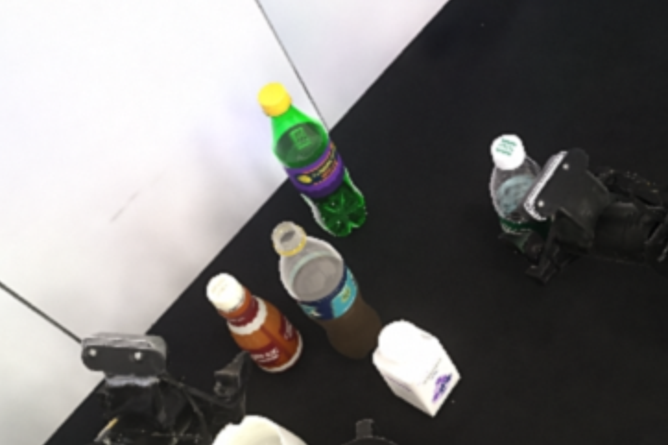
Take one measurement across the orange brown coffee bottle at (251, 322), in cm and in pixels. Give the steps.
Actual span ≈ 5.4 cm
Endpoints: (235, 339), (271, 303)
Span in pixels = √((271 − 235)² + (339 − 303)²) = 51 px
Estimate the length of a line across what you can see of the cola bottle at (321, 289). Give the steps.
Actual span ≈ 5.9 cm
Endpoints: (300, 305), (348, 270)
Span in pixels = √((348 − 300)² + (305 − 270)²) = 59 px
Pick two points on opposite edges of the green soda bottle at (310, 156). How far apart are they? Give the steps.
Actual span ≈ 6.1 cm
Endpoints: (285, 171), (333, 144)
Span in pixels = √((333 − 285)² + (171 − 144)²) = 55 px
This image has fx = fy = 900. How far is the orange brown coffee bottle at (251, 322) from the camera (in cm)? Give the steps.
Depth = focal length × actual span ÷ span in pixels = 900 × 5.4 ÷ 51 = 95.3 cm
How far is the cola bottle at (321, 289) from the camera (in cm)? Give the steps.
Depth = focal length × actual span ÷ span in pixels = 900 × 5.9 ÷ 59 = 90.0 cm
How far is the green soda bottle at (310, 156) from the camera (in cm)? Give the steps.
Depth = focal length × actual span ÷ span in pixels = 900 × 6.1 ÷ 55 = 99.8 cm
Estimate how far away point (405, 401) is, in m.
0.987
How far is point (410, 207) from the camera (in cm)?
110.2
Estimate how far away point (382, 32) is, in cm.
117.5
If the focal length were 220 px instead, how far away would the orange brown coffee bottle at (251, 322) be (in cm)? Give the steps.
Depth = focal length × actual span ÷ span in pixels = 220 × 5.4 ÷ 51 = 23.3 cm
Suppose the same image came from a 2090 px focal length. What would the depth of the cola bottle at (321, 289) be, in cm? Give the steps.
Depth = focal length × actual span ÷ span in pixels = 2090 × 5.9 ÷ 59 = 209.0 cm
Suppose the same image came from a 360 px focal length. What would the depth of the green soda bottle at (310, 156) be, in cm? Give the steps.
Depth = focal length × actual span ÷ span in pixels = 360 × 6.1 ÷ 55 = 39.9 cm
